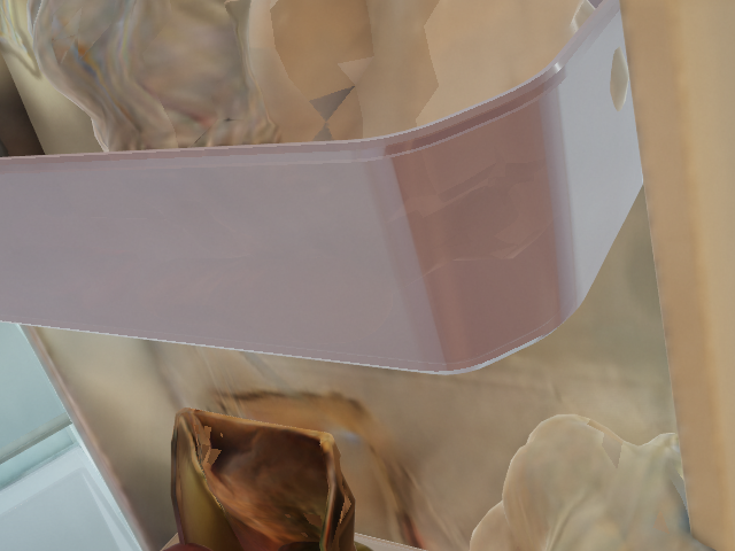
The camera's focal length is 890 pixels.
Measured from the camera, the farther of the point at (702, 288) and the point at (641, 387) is the point at (641, 387).
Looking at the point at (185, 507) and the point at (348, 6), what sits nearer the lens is the point at (348, 6).
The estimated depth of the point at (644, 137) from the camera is 29 cm.
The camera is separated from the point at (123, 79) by 30 cm.
